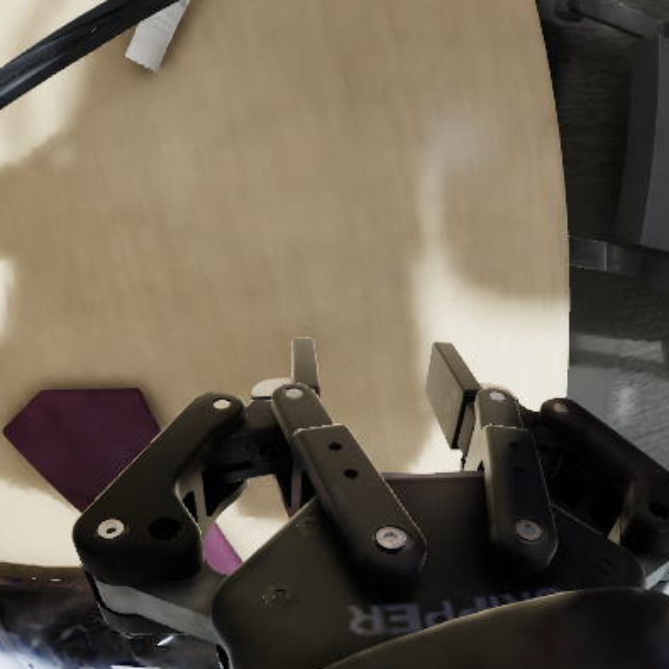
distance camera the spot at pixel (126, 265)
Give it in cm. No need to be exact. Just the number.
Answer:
21
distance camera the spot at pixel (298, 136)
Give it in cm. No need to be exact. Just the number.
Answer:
20
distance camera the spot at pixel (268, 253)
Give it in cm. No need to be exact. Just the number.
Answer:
21
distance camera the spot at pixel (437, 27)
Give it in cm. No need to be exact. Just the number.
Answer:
18
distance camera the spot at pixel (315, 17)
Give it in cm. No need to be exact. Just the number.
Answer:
18
